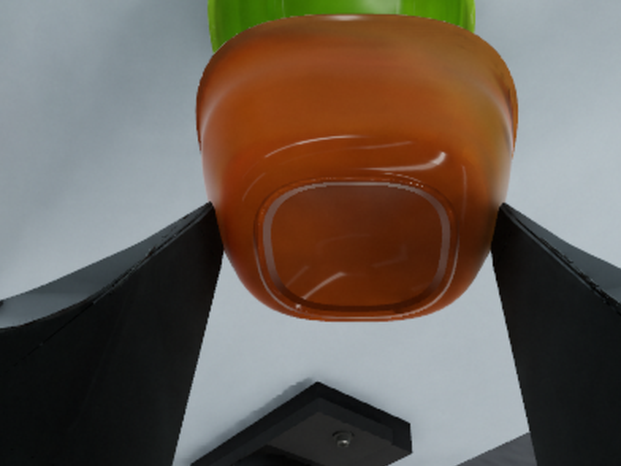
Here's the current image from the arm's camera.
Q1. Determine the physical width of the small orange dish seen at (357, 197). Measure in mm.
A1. Probably around 79 millimeters.

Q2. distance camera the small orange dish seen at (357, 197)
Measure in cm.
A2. Close to 12.6 centimeters.

